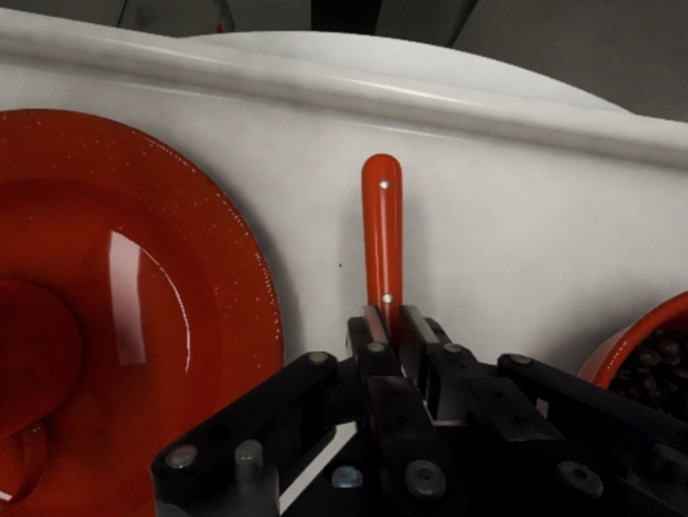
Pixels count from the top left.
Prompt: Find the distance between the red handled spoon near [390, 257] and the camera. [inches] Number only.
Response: 6.7

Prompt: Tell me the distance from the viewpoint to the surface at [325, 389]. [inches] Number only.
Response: 4.4

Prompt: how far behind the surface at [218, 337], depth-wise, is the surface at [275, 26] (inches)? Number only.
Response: 30.5

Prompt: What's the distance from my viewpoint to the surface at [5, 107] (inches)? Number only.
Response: 8.6

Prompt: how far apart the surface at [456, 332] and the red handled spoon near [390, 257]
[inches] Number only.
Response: 3.4

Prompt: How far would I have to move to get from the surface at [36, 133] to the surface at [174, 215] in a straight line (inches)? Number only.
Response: 3.3

